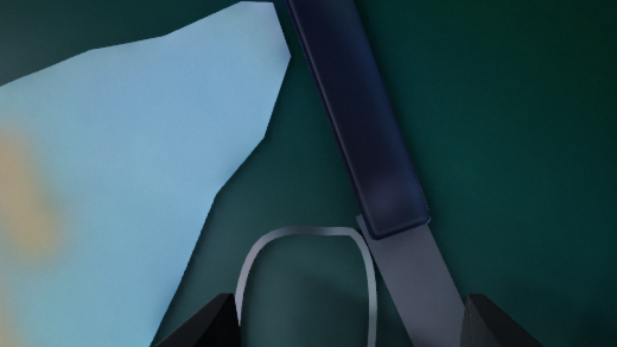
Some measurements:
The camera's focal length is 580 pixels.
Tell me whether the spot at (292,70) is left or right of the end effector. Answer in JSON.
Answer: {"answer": "left"}
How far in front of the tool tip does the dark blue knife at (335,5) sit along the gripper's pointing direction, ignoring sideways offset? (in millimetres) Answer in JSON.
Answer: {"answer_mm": 58}
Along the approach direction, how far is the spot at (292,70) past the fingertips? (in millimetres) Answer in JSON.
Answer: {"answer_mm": 54}
